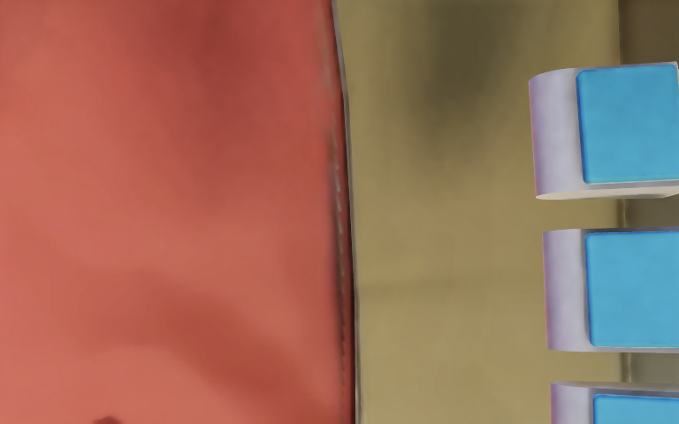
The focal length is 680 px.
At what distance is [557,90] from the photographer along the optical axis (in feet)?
0.44

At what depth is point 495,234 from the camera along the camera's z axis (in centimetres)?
26.7

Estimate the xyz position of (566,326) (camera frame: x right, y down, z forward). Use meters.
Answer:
(0.045, 0.023, 0.136)

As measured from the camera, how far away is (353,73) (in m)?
0.24

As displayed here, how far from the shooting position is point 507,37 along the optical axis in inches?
10.58

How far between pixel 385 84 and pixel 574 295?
0.428 feet

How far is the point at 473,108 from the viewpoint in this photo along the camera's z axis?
26.3cm

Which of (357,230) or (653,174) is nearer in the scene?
(653,174)

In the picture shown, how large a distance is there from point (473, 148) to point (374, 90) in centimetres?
4.8

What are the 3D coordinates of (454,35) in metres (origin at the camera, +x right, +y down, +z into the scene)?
(0.044, -0.067, 0.258)

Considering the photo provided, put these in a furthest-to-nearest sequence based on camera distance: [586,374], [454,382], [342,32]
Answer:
[586,374]
[454,382]
[342,32]

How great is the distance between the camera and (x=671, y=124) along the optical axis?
0.419 ft

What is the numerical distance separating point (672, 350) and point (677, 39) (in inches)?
6.93

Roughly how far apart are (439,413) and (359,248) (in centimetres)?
7.1

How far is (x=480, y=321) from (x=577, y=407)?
5.13 inches

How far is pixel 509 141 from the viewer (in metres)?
0.27

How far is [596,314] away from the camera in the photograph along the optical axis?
0.13 meters

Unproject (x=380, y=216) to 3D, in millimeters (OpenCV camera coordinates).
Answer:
(15, 2, 246)

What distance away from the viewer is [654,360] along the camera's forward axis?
283mm

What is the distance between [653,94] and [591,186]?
21mm

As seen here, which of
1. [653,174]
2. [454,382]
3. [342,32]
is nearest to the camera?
[653,174]

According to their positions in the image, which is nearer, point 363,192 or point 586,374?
point 363,192
